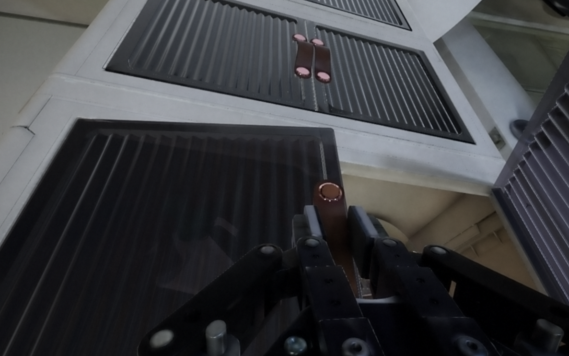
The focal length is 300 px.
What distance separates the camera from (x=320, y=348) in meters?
0.07

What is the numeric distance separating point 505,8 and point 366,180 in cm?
134.5

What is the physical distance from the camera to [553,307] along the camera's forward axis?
8.7 cm

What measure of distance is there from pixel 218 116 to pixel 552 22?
1.57m

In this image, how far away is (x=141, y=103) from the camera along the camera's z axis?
0.25m

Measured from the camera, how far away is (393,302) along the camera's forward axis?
91mm

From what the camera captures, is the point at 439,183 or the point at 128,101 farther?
the point at 439,183

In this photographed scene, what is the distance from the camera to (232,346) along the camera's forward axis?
8.0cm

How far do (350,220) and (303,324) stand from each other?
0.08 metres

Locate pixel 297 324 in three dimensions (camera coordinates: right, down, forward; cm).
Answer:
(0.4, 4.0, 8.1)

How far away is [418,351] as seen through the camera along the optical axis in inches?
2.90

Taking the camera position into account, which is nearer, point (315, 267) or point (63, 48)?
point (315, 267)

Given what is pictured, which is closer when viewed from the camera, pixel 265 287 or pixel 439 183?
pixel 265 287

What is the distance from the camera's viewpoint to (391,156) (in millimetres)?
291

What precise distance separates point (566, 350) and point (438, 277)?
1.50 inches

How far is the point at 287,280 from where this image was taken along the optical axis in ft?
0.37

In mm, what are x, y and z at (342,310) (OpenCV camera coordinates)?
(15, 35, 78)

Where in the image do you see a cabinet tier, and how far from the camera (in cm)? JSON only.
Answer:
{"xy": [364, 92], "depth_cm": 36.6}
